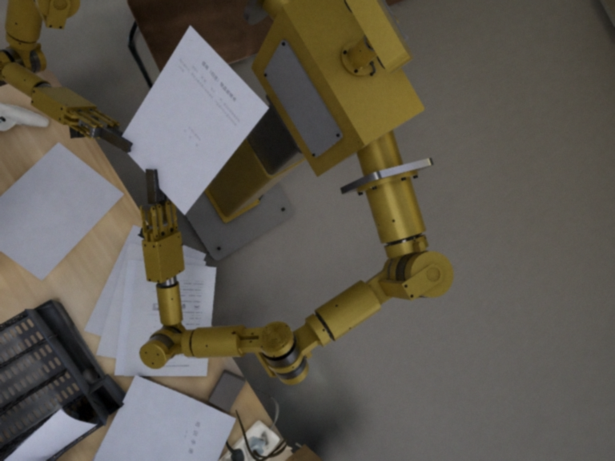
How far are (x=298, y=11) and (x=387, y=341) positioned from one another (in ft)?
5.755

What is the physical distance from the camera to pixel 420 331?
7.706 ft

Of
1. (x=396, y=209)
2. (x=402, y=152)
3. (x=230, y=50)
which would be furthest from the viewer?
(x=402, y=152)

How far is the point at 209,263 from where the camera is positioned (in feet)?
6.636

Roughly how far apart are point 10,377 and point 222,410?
524 mm

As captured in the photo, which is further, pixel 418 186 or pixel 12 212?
pixel 418 186

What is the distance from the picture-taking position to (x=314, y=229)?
87.50 inches

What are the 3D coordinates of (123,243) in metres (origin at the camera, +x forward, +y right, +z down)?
(1.229, -0.493, 0.035)

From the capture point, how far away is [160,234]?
0.966 m

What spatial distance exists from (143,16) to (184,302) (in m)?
1.237

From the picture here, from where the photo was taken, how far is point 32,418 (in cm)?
110.1

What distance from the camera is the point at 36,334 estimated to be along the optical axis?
3.704 ft

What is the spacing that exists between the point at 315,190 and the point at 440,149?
80.9cm

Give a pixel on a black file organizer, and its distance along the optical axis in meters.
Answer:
(103, 390), 1.160 meters

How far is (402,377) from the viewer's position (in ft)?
7.464

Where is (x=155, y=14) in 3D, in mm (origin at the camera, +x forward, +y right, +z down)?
(1844, -611, -872)

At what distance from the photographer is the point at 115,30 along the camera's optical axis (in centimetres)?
202.5

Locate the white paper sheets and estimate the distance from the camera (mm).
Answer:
[199,103], 866 mm

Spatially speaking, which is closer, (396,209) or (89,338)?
(396,209)
